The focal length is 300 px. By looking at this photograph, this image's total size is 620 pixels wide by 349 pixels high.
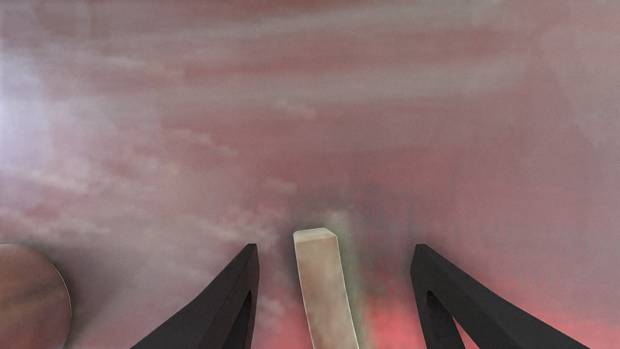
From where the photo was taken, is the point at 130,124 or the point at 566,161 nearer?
the point at 566,161

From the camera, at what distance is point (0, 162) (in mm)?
137

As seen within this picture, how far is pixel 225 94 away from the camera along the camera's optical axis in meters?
0.122

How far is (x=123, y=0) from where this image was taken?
12.7 centimetres

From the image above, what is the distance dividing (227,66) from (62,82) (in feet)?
0.248

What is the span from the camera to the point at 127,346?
0.131 meters

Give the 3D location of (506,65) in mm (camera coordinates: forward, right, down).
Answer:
(107, 70, -39)

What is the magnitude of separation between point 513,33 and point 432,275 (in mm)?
89

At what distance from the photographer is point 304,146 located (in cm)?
11.8

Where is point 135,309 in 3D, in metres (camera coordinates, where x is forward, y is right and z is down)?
(0.130, -0.075, 0.058)

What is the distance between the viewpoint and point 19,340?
0.356ft

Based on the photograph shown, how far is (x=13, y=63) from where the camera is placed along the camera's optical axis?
135mm

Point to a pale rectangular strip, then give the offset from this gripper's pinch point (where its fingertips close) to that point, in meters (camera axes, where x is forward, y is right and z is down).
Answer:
[326,332], offset (-0.005, -0.004, 0.024)

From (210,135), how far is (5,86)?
0.329ft

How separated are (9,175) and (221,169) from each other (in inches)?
3.98

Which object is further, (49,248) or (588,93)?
(49,248)

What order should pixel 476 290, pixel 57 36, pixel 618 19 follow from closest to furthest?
1. pixel 476 290
2. pixel 618 19
3. pixel 57 36

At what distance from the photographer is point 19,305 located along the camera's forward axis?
4.37 inches
